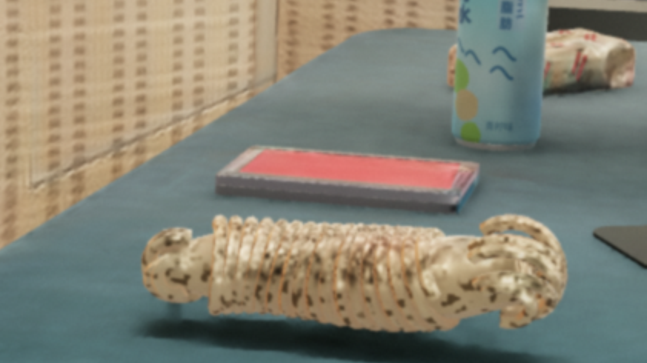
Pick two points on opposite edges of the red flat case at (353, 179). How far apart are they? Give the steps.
Actual size ≈ 13.8 cm
Edge pixels: (221, 169), (474, 189)
Size in pixels = √((474 − 221)² + (189 − 169)²) = 254 px
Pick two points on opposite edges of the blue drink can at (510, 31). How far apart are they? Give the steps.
Actual size ≈ 5.6 cm
Edge pixels: (458, 28), (547, 34)
Size in pixels = √((547 − 458)² + (34 − 28)²) = 89 px
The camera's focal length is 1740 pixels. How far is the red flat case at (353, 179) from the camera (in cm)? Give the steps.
Depth = focal length × actual size ÷ size in pixels = 1740 × 13.8 ÷ 254 = 94.5 cm
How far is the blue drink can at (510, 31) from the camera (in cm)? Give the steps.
Depth = focal length × actual size ÷ size in pixels = 1740 × 5.6 ÷ 89 = 109.5 cm
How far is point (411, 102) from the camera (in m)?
1.282
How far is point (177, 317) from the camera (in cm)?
71.0
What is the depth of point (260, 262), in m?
0.669
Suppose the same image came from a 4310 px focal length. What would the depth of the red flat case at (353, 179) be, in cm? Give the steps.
Depth = focal length × actual size ÷ size in pixels = 4310 × 13.8 ÷ 254 = 234.2 cm
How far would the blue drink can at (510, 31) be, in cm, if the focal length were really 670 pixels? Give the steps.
Depth = focal length × actual size ÷ size in pixels = 670 × 5.6 ÷ 89 = 42.2 cm
